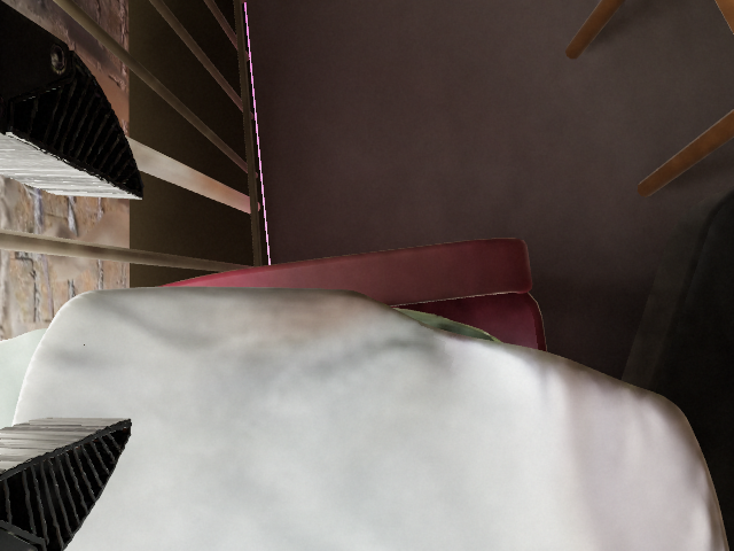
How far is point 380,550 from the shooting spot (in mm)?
208

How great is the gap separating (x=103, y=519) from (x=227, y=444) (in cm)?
4.9

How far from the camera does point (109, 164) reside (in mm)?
167

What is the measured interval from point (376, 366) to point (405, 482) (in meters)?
0.038

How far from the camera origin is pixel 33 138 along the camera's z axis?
0.133 m

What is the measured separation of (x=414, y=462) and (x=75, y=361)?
11.9 cm

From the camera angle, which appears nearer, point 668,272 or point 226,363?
point 226,363

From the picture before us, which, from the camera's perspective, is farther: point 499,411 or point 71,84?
point 499,411

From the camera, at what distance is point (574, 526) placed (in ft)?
0.665

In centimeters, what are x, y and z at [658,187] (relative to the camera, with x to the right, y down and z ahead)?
(46.0, -13.8, 102.9)

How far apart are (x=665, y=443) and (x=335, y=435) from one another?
0.103 metres

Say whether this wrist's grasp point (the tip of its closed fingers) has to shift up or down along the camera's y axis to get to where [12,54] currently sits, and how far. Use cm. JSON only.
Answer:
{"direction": "up", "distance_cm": 5.1}

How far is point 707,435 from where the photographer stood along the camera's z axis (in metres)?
0.801

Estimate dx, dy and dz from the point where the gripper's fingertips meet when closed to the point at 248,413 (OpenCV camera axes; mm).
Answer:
(38, 37, 25)

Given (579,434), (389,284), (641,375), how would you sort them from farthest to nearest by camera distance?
(641,375), (389,284), (579,434)

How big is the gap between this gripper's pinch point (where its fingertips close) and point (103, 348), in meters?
0.037

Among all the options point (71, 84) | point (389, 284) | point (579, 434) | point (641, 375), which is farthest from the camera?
point (641, 375)

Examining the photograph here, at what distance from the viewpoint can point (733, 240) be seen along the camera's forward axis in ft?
2.670

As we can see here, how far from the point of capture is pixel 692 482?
0.663 feet

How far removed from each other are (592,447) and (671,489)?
0.027 metres

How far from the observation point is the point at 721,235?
2.675 ft

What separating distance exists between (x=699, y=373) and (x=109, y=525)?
772mm

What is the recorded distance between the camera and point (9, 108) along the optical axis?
0.125 meters

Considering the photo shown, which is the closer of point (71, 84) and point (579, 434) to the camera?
point (71, 84)

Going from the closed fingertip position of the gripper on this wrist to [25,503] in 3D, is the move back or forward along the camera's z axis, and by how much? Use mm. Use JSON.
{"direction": "back", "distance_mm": 55}

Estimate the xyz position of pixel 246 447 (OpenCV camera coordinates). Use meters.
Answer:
(-0.040, 0.056, 0.214)

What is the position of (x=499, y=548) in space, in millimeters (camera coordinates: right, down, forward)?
(42, 86, 205)
